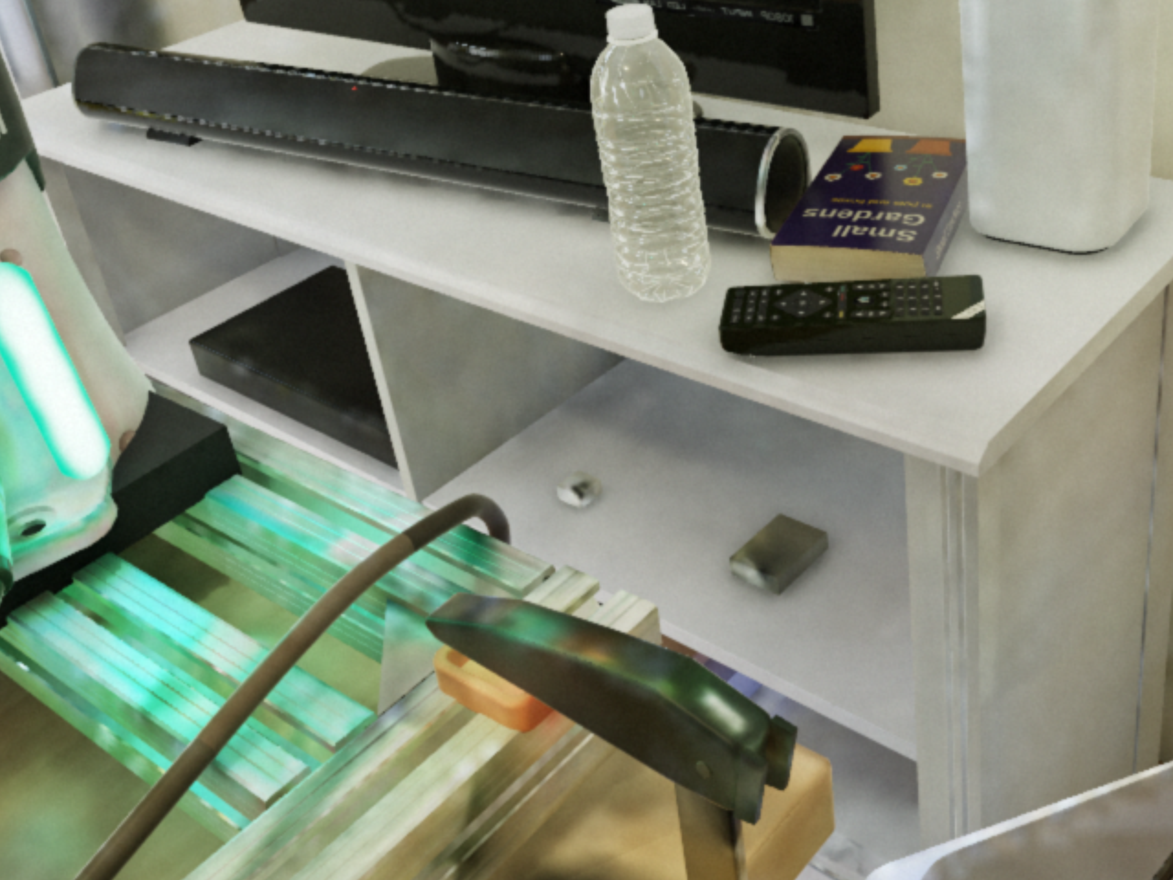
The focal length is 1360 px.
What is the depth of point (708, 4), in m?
1.082
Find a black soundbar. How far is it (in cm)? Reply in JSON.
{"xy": [264, 96], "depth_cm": 119.9}
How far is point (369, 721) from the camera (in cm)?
37.3
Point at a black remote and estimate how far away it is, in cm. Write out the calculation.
Position in the image: (948, 323)
Opposite edges: (720, 320), (985, 312)
Span in the image = √((985 − 720)² + (320 − 312)²) = 265 px
Physical span ≈ 15.8 cm
Distance from the camera = focal length × physical span / span in the image = 1360 × 15.8 / 265 = 81.1 cm
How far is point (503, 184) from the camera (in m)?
1.066
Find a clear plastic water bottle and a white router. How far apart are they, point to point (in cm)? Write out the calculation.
Clear plastic water bottle: at (649, 154), depth ≈ 84.9 cm
White router: at (1073, 180), depth ≈ 86.7 cm
Gap in the image plane ≈ 27.0 cm
Depth gap = 86.7 − 84.9 = 1.8 cm
Straight-line distance = √(gap in the image plane² + depth gap²) = √(27.0² + 1.8²) = 27.1 cm
